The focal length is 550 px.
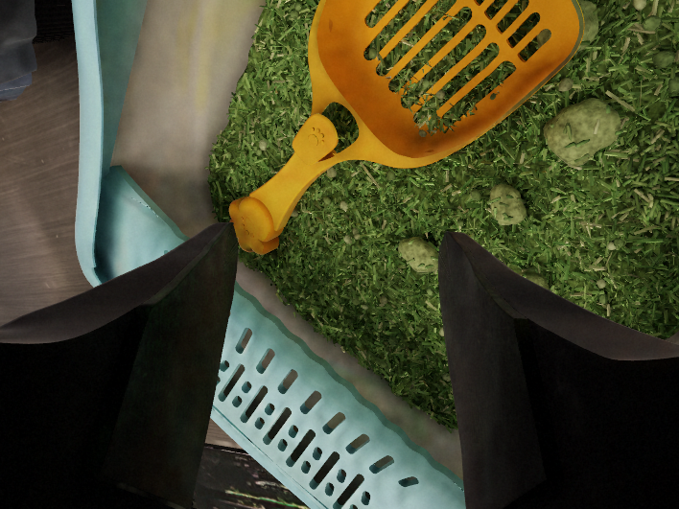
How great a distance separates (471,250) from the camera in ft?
0.408

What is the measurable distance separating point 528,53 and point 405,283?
14.5 centimetres

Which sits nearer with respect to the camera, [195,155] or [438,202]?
[438,202]

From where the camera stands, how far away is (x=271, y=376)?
296mm

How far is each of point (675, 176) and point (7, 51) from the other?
0.366m

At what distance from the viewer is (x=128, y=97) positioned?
0.294 metres

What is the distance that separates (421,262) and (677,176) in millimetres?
129

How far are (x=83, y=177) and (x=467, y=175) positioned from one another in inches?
7.91

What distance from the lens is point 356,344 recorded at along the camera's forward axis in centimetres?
37.0

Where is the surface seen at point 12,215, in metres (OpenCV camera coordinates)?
(-0.330, -0.040, 0.554)

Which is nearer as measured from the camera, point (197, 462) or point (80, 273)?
point (197, 462)

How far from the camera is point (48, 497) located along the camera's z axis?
0.064 metres

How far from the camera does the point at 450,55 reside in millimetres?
276

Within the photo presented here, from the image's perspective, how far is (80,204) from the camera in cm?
29.8

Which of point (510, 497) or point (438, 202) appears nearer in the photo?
point (510, 497)

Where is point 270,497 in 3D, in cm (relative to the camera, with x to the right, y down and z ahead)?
(-6.3, 22.4, 50.1)

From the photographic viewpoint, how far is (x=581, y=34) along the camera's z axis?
8.59 inches
